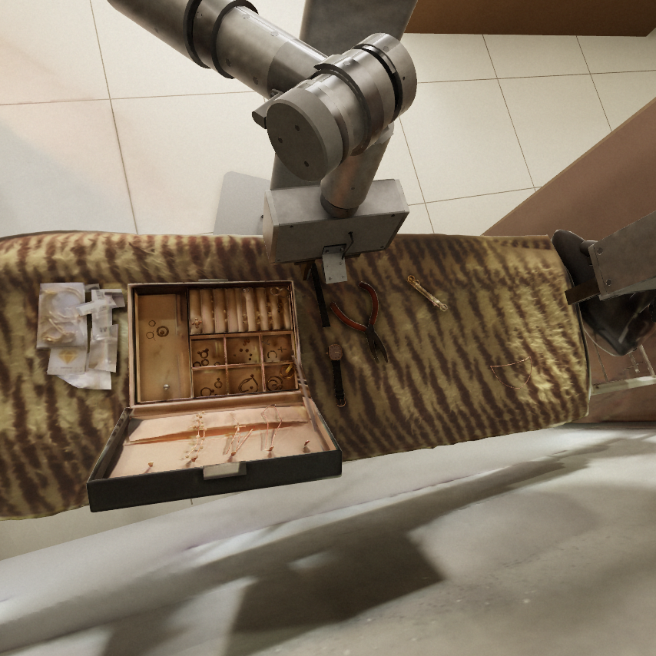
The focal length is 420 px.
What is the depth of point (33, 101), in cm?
139.3
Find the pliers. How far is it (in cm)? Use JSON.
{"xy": [372, 338], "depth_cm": 61.0}
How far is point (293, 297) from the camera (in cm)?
54.4
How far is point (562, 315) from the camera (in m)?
0.68
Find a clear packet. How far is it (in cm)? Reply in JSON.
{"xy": [97, 359], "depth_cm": 52.0}
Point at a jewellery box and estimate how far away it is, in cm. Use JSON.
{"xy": [254, 458], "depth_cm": 39.4}
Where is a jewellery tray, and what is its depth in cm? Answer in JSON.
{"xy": [158, 368], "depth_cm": 51.1}
